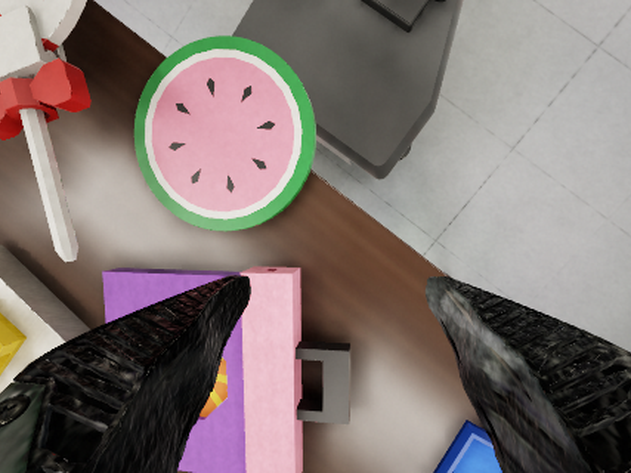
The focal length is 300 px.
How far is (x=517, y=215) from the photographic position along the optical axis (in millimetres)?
996

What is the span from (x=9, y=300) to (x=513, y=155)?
121.1cm

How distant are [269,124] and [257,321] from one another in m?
0.132

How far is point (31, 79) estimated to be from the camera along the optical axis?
7.24 inches

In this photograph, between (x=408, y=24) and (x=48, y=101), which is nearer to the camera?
(x=48, y=101)

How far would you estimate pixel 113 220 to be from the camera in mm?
244

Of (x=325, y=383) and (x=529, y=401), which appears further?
(x=325, y=383)

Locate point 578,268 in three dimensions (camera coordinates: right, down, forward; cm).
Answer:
(89.9, 10.8, 97.4)

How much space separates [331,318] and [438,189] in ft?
3.117

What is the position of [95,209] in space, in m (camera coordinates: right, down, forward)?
(-0.169, -0.021, 0.245)

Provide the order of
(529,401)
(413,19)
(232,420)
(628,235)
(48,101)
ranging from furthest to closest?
(628,235) > (413,19) > (232,420) > (48,101) > (529,401)

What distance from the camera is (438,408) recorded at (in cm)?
20.9

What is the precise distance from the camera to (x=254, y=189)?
21.3cm

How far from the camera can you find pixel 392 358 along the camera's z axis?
0.695 ft

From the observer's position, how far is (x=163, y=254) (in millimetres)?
238

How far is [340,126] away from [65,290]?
68.4cm

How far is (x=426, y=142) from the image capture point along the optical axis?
1.033 m
